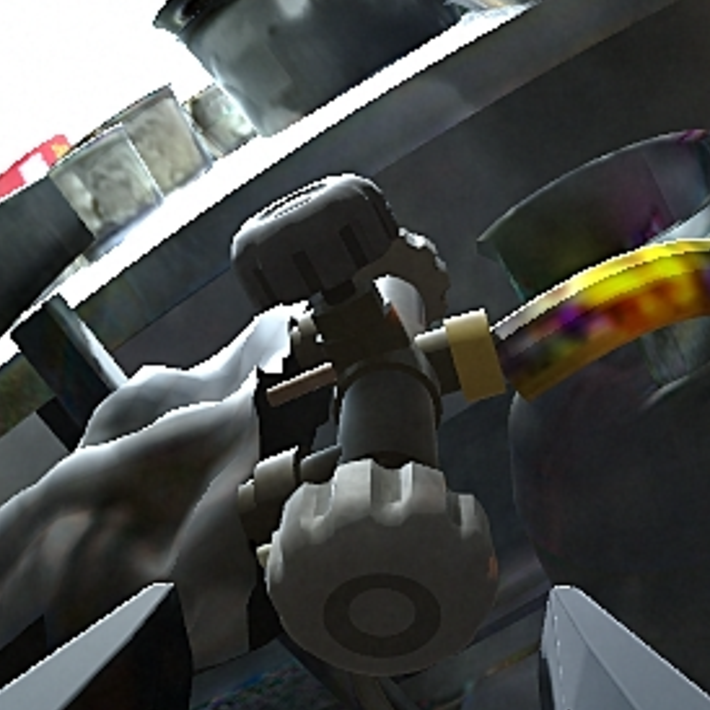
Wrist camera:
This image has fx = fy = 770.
The gas valve knob at (387, 545) appears at a camera distance of 0.082 meters.
The spot at pixel (86, 589) has a depth from the camera of 0.119 meters.
Seen from the camera, the spot at pixel (130, 133) lies at a depth of 0.864 meters.
